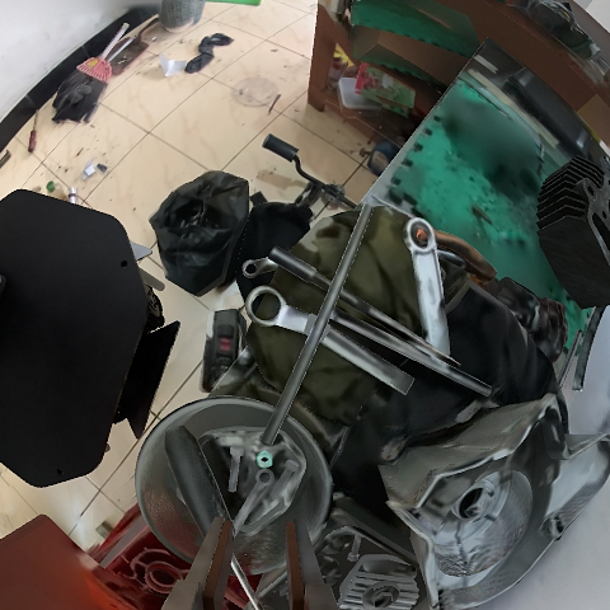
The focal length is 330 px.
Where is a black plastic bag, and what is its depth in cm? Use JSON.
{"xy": [195, 243], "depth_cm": 72.7}
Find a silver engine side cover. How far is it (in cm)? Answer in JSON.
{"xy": [502, 505], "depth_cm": 19.3}
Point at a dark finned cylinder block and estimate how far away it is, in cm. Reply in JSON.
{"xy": [568, 207], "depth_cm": 20.6}
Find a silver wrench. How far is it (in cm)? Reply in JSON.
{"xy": [432, 298], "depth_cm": 23.7}
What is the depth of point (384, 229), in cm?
25.1
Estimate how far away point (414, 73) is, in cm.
83.8
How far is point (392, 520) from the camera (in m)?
0.22
